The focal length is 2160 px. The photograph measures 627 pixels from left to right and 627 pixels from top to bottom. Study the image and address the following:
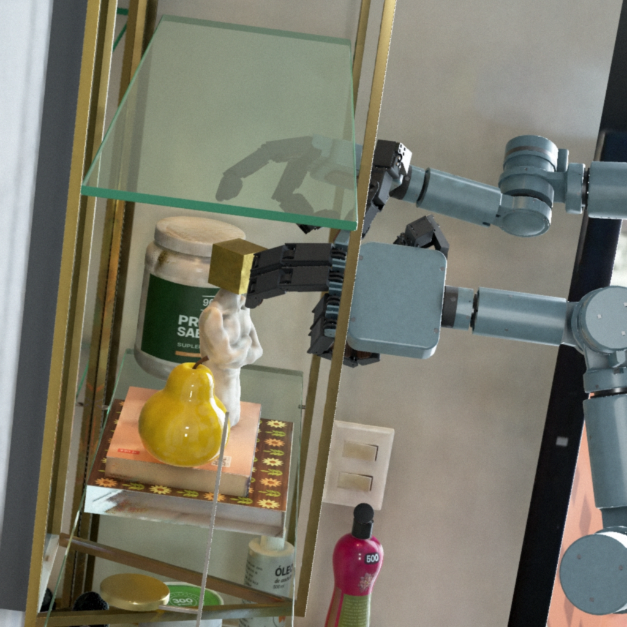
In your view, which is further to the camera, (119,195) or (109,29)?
(109,29)

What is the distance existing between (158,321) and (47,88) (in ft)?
2.292

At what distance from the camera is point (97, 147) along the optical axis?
2.101 meters

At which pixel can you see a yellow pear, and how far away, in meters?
(198, 422), 2.237 meters

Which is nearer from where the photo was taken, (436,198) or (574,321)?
(574,321)

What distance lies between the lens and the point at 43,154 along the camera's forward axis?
6.618 ft

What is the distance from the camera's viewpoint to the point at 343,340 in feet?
6.763

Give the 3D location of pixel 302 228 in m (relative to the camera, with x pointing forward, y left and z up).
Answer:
(2.490, 0.013, 0.098)

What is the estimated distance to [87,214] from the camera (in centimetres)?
212.2

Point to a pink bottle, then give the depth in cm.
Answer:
(351, 580), 270.4 cm

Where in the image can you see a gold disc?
(131, 593)

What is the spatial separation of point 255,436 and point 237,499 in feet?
0.427

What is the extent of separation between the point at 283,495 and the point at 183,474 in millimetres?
111

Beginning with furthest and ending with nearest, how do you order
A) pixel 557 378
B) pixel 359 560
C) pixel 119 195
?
pixel 557 378
pixel 359 560
pixel 119 195

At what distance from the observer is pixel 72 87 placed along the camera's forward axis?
1997 mm

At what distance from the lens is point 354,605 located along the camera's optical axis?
2719 mm

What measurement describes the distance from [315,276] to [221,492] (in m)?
0.280

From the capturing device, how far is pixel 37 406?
209.6 cm

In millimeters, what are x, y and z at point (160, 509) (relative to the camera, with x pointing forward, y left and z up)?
(2261, 160, -205)

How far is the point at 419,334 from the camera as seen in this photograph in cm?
211.6
